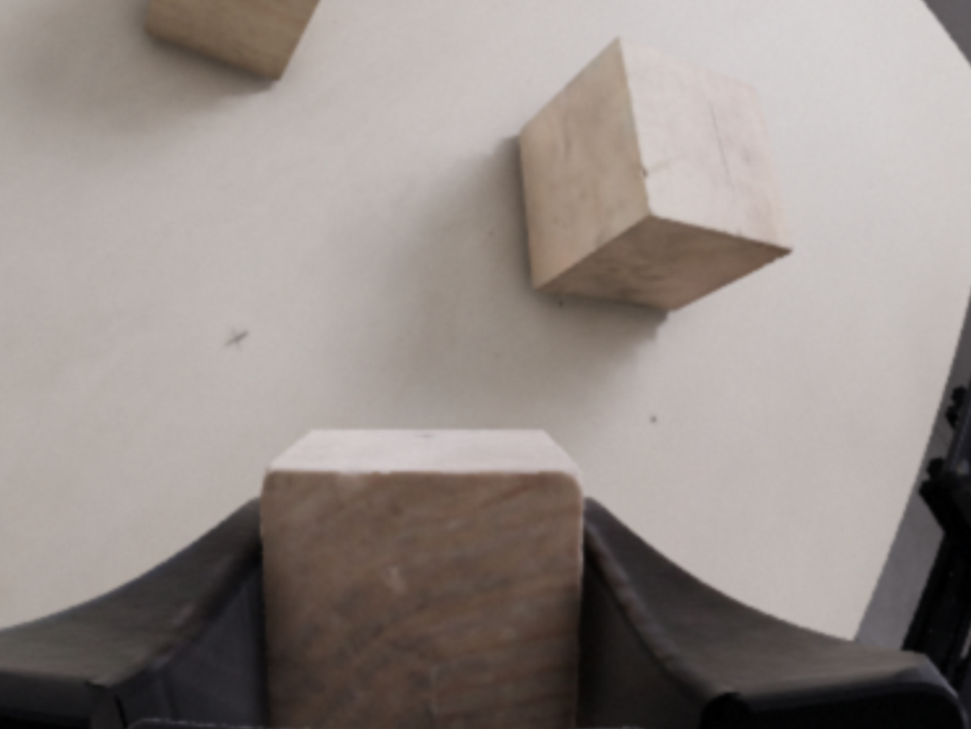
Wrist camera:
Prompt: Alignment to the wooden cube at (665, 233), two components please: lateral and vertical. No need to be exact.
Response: 3 inches right, 1 inch up

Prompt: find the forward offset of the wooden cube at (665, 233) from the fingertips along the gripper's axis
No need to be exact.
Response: 7 inches

